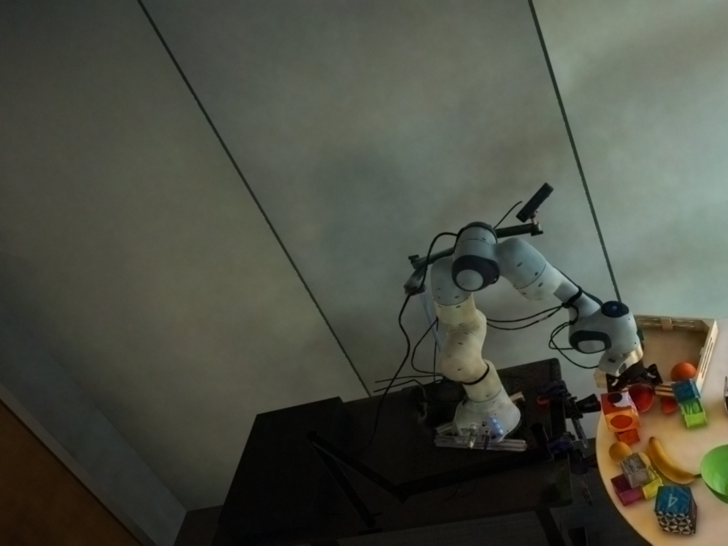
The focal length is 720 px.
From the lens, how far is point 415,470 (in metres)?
2.282

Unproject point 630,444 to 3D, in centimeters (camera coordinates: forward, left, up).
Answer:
(198.9, -75.1, -48.3)

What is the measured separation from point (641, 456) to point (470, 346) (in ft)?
1.764

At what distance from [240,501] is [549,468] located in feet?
3.346

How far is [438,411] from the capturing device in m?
2.451

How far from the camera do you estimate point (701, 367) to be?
203.4cm

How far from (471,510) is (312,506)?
0.504 metres

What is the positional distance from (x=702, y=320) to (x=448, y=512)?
0.971 meters

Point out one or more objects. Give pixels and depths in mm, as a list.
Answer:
- yellow banana [660,463]: 1863 mm
- green block [697,412]: 1915 mm
- purple block [634,494]: 1834 mm

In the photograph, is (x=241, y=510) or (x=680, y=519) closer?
(x=680, y=519)

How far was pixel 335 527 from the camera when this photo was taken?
225.0 centimetres

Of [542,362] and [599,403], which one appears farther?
[542,362]

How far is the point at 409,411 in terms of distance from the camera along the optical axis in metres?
2.533

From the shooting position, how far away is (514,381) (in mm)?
2429

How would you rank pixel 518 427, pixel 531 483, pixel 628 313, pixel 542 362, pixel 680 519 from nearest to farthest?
pixel 680 519 < pixel 628 313 < pixel 531 483 < pixel 518 427 < pixel 542 362

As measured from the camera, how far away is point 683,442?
1.922m

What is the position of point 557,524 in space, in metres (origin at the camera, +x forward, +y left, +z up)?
(2.455, -0.668, -0.870)

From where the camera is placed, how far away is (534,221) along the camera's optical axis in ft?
7.469
